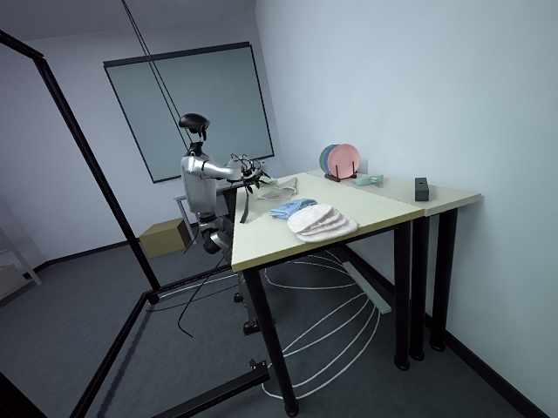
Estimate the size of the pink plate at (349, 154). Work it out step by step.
Actual size: about 20.0 cm
Edges: (343, 143), (343, 178)
Apparent size = 178 - 143 = 35 px
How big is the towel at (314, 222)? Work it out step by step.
Actual size: about 19.1 cm
Edges: (290, 229), (346, 215)
Apparent size = sqrt((346 - 290)^2 + (229 - 215)^2) = 58 px
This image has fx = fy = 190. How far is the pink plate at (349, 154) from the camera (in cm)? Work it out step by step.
Distance from the camera = focal length * actual size / apparent size = 190 * 20.0 / 35 = 108.6 cm
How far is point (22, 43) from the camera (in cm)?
96.9
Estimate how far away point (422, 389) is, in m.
0.774
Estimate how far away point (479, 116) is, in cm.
57.2
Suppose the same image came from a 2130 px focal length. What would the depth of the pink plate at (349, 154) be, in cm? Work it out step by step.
Distance from the camera = focal length * actual size / apparent size = 2130 * 20.0 / 35 = 1217.1 cm
